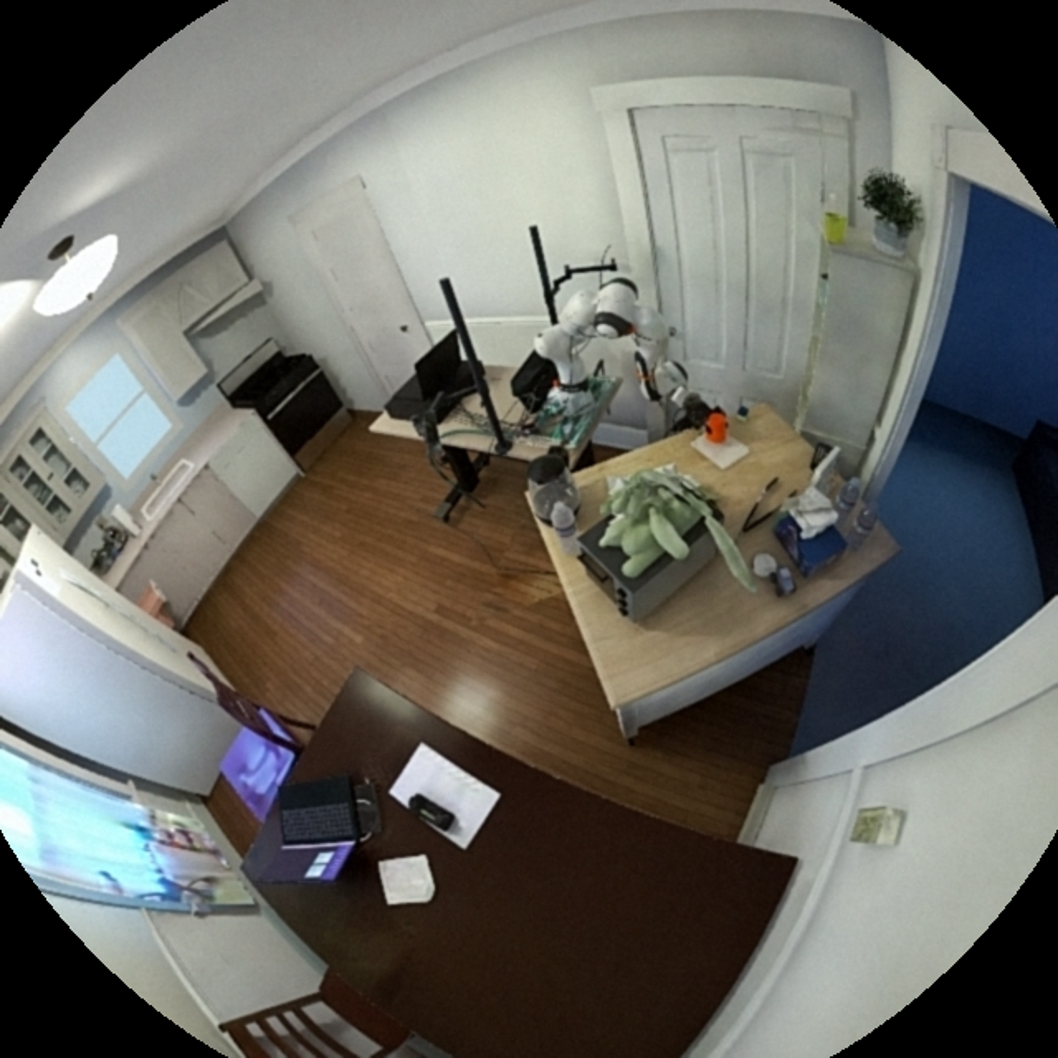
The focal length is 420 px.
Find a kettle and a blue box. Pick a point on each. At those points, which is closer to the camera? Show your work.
Kettle: at (551, 480), depth ≈ 116.4 cm
Blue box: at (805, 557), depth ≈ 97.1 cm
Depths: 97.1 < 116.4
Closer: blue box
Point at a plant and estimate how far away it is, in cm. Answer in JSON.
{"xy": [886, 222], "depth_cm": 67.3}
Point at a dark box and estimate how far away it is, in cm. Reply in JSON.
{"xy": [653, 579], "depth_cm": 93.7}
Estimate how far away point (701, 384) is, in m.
2.096
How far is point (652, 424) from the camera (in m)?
2.486
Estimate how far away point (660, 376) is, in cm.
141.0
